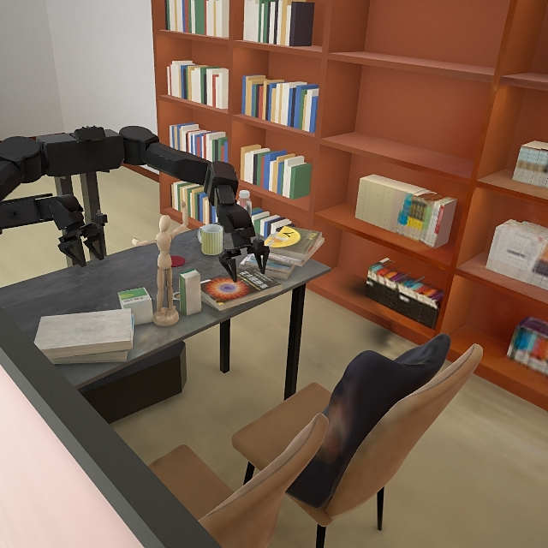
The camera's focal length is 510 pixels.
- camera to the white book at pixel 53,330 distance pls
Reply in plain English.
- The distance between the camera and the white book at pixel 53,330 comes out to 1.31 m.
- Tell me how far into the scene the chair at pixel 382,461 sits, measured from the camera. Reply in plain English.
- The estimated depth of the chair at pixel 382,461 from the camera is 1.23 m.
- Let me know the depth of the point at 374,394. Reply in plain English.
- The point at 374,394 lies at roughly 1.20 m from the camera.
